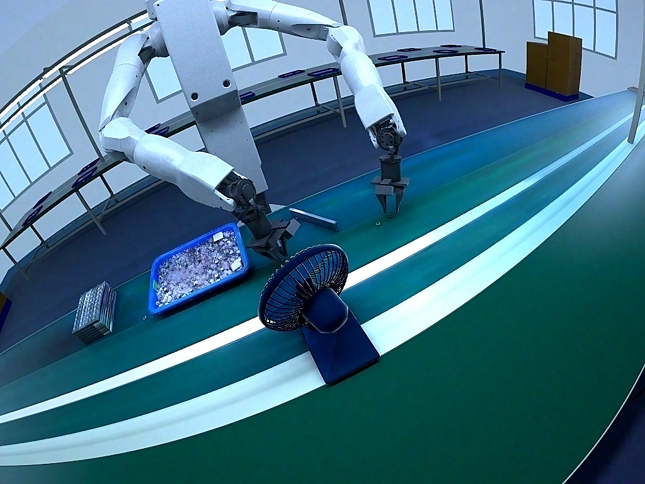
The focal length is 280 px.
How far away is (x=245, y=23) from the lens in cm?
82.1

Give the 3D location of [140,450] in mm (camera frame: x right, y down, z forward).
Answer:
(-410, 470, 426)

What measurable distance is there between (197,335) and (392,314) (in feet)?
1.584

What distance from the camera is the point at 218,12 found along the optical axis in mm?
722

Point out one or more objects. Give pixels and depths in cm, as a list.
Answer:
- desk fan (319,319): 46.5 cm
- grey strip (324,222): 83.9 cm
- silver rectangular strip (102,288): 76.5 cm
- blue plastic tray (152,283): 78.8 cm

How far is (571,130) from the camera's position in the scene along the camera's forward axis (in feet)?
3.535

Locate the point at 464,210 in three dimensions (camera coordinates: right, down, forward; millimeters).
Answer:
(433, -97, 790)

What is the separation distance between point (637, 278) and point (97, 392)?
1549 millimetres

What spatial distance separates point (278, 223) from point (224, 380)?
15.25 inches

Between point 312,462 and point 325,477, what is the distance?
0.123 ft

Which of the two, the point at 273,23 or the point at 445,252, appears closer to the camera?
the point at 445,252

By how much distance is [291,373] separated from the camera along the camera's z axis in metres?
0.536

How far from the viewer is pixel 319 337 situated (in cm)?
57.4

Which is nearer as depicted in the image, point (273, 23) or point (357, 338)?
point (357, 338)

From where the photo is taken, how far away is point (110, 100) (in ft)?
2.016

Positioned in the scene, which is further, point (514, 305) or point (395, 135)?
point (395, 135)

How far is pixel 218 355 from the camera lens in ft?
1.963

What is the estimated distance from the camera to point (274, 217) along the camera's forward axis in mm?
960
